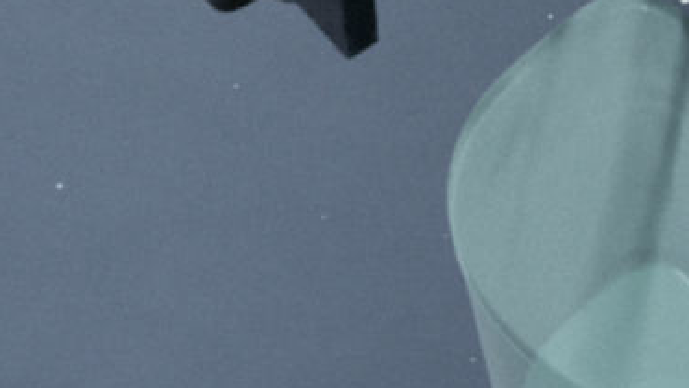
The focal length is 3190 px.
Along the viewing direction, how far away is the point at (350, 117)? Reply in plain English.
The range from the camera to the point at (350, 117) is 91.8 cm.
quick q: the point at (154, 159) under 200 cm from the cam?
yes
Please tell me the depth of the point at (36, 285) as seen from the camera. Reply in plain English.
The depth of the point at (36, 285) is 90.3 cm.
i need the depth for the point at (379, 254)
Reply in plain English.
The point at (379, 254) sits 89.6 cm from the camera.
depth from camera for the point at (17, 146)
Reply in plain English.
The scene depth at the point at (17, 146) is 92.5 cm.
Guess how far the point at (281, 254) is from the lens. Reply in plain English.
The distance from the camera to the point at (281, 254) comes out to 89.9 cm.
